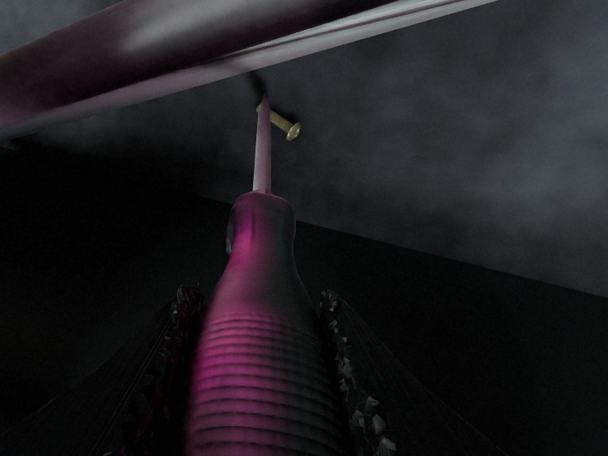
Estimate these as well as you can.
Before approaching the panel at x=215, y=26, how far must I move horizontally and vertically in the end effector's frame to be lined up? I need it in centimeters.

left by 1.3 centimeters / up by 5.2 centimeters

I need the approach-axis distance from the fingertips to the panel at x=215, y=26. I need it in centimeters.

4.2 centimeters

